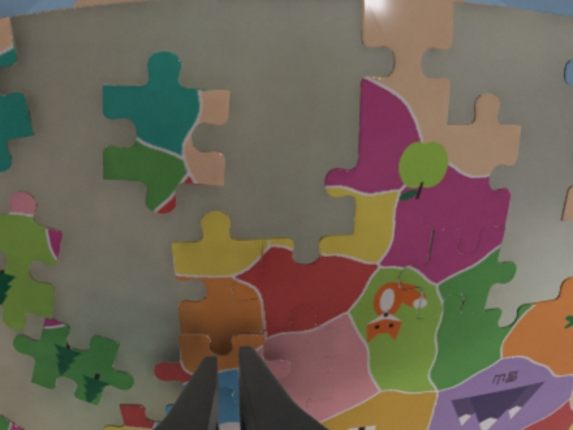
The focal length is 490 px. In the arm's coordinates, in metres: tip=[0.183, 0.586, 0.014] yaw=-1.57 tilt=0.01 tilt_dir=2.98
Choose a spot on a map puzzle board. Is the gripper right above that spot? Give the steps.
Map puzzle board: pixel (375, 50)
Where the gripper would land: (227, 336)
Error right in the picture ~ 0.032 m
Error up in the picture ~ 0.072 m
Picture right, in the arm's axes = (cos(yaw), sin(yaw)) = (cos(-1.57), sin(-1.57)) = (0.001, -1.000)
Picture up, in the arm's axes = (-sin(yaw), cos(yaw)) = (1.000, 0.001)
Move = error right * picture right + error up * picture up = 0.032 * (0.001, -1.000) + 0.072 * (1.000, 0.001) = (0.072, -0.032) m
Goal = tip + move = (0.183, 0.586) + (0.072, -0.032) = (0.255, 0.554) m
Distance to move = sqrt(0.072**2 + (-0.032)**2) = 0.079 m
Lined up (within 0.02 m)? 0.079 >= 0.02, so no
